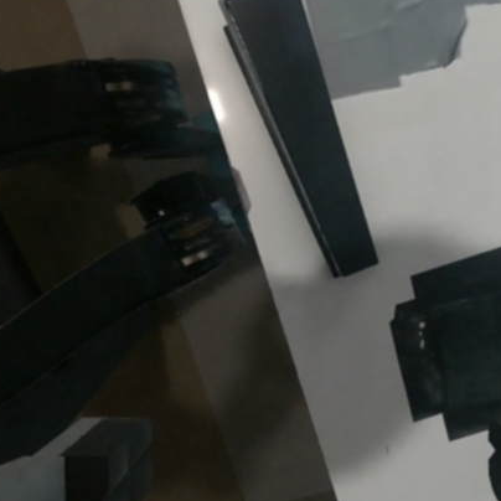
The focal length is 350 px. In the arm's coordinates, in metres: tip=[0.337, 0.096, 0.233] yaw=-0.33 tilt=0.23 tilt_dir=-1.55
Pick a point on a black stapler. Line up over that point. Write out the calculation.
Black stapler: pixel (345, 237)
Going straight down, the gripper lands at: (292, 260)
Gap right in the image ≈ 0.029 m
Gap up in the image ≈ 0.024 m
Image right, in the arm's axes = (cos(yaw), sin(yaw)) = (cos(-0.33), sin(-0.33)) = (0.946, -0.324)
Image up, in the arm's axes = (-sin(yaw), cos(yaw)) = (0.324, 0.946)
Move = gap right · image right + gap up · image up = 0.029 · (0.946, -0.324) + 0.024 · (0.324, 0.946) = (0.035, 0.013) m
Goal = tip + move = (0.337, 0.096) + (0.035, 0.013) = (0.372, 0.109) m
Distance to move = √(0.035² + 0.013²) = 0.037 m
Lined up already (within 0.02 m)? 0.037 ≥ 0.02, so no
